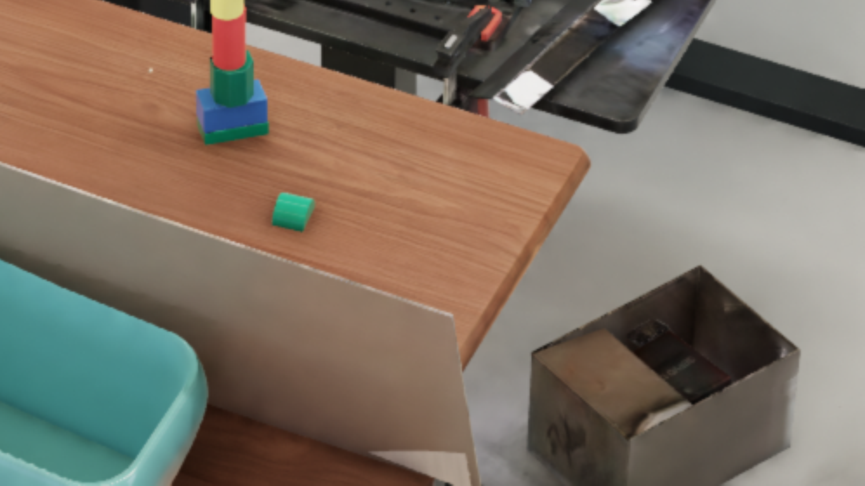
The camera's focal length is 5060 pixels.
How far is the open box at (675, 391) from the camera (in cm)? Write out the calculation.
True size ≈ 28.8 cm
Edges: (540, 462), (784, 336)
Size in the image = sqrt((784 - 540)^2 + (462 - 336)^2) = 275 px
Depth = focal length * true size / size in the image = 5060 * 28.8 / 275 = 529.9 cm
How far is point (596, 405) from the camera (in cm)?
520.5
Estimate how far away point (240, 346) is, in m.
4.414
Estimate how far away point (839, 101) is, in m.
5.737
